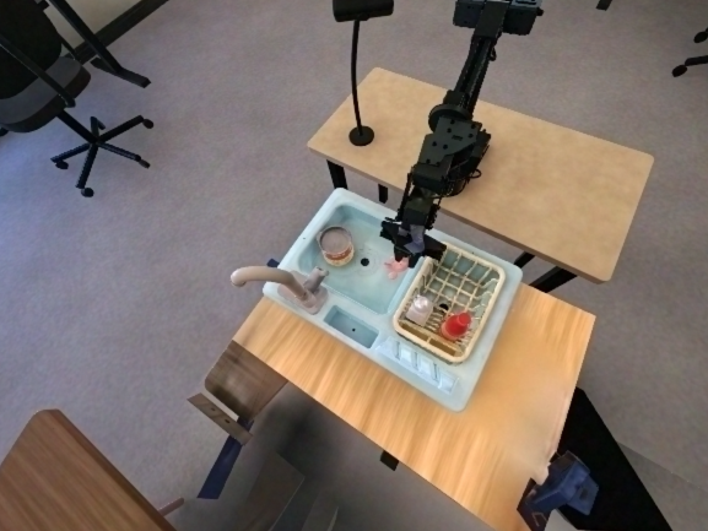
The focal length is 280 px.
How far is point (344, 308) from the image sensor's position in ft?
1.627

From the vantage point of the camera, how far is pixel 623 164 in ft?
2.192

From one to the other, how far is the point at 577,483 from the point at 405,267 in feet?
1.216

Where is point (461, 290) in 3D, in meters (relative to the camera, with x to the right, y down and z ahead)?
(0.202, 0.045, 0.531)

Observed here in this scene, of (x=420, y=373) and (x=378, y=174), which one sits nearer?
(x=420, y=373)

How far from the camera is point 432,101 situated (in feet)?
2.674

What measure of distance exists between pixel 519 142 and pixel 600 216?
263 mm

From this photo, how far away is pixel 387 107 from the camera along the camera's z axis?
2.708 feet

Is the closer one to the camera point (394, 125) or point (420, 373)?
point (420, 373)

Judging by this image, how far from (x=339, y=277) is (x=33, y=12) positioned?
1.838m

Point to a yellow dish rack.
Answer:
(433,341)

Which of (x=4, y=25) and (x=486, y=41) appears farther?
(x=4, y=25)

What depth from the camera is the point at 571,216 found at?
634mm

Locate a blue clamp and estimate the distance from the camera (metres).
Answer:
[557,493], 0.382 metres

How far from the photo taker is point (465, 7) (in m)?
0.361

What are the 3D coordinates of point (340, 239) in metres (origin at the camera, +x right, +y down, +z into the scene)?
(-0.029, -0.052, 0.558)

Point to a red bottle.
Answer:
[454,324]

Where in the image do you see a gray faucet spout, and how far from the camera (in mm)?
[247, 274], 360 mm

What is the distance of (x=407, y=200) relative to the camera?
1.104ft

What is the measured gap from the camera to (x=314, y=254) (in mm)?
589

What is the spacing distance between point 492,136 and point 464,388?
649 millimetres
